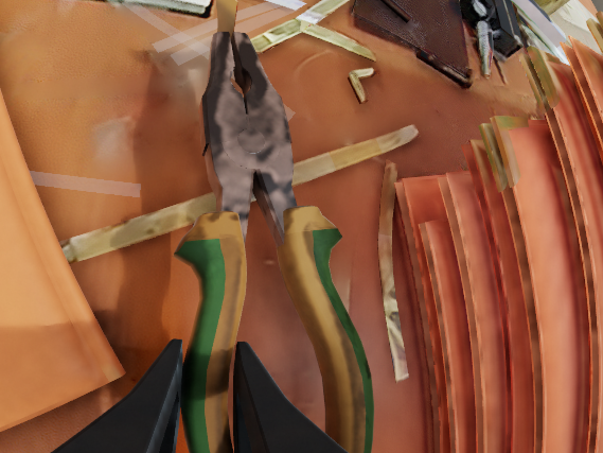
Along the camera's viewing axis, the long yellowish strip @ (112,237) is 5.1 in out.
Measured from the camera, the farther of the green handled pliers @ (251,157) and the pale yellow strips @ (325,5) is the pale yellow strips.
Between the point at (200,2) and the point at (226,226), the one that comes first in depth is the point at (226,226).
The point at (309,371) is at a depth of 6.0 in.
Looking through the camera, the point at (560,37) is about 11.2 in away.
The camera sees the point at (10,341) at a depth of 3.7 in.
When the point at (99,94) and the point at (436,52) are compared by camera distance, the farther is the point at (436,52).
